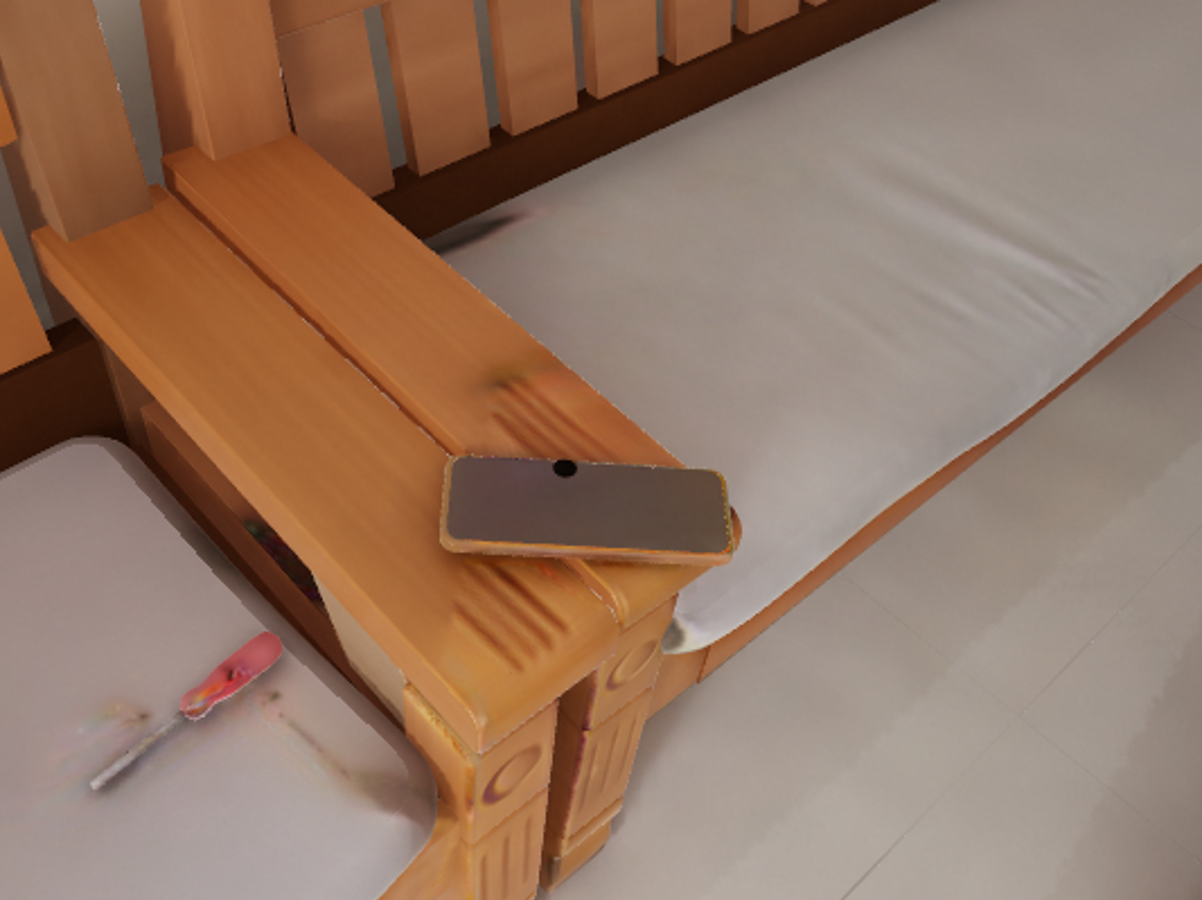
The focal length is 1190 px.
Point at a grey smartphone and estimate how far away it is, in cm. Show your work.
Location: (483, 497)
Edges: (442, 502), (730, 518)
Apparent size = √((730 − 442)² + (518 − 502)²) = 288 px
Actual size ≈ 18.6 cm
Depth = focal length × actual size ÷ apparent size = 1190 × 18.6 ÷ 288 = 76.9 cm
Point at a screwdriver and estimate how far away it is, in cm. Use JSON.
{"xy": [240, 673], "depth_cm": 84.8}
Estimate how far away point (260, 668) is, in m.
0.858
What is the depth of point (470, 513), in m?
0.752
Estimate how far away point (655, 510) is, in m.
0.766
